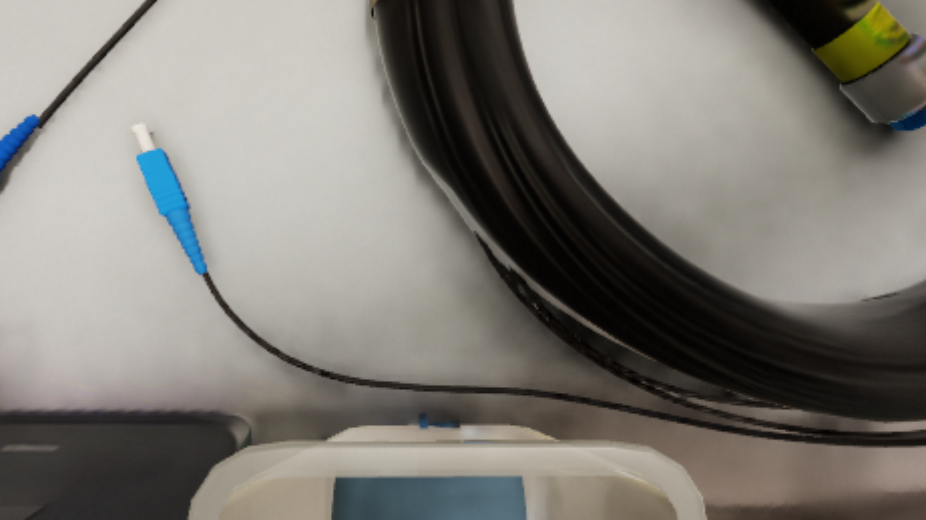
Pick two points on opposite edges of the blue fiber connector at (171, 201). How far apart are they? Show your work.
Physical size ≈ 4.8 cm
Edges: (149, 150), (202, 273)
Size in the image = sqrt((202 - 149)^2 + (273 - 150)^2) = 134 px
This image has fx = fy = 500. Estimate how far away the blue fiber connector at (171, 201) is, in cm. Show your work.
Depth = focal length * physical size / size in the image = 500 * 4.8 / 134 = 17.9 cm
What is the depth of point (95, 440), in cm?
16.7
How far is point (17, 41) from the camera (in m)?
0.187
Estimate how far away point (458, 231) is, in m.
0.192
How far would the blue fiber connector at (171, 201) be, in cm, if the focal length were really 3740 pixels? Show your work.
Depth = focal length * physical size / size in the image = 3740 * 4.8 / 134 = 134.0 cm
